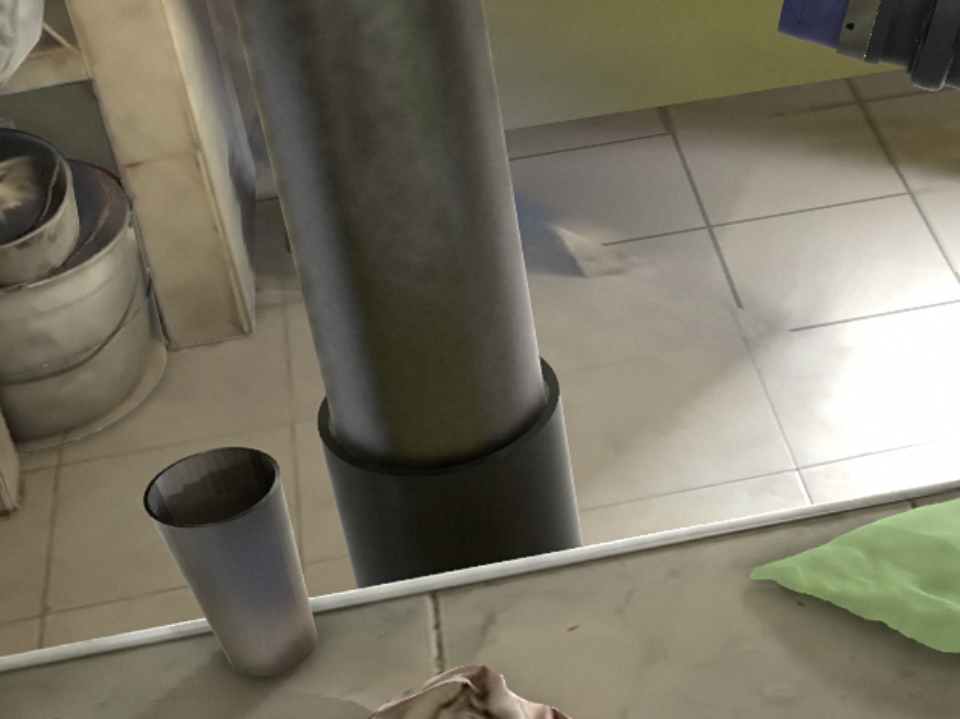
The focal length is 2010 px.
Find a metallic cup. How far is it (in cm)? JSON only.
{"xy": [233, 529], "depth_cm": 95.0}
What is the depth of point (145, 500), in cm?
96.4
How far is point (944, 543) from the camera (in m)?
1.02
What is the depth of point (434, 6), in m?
1.09
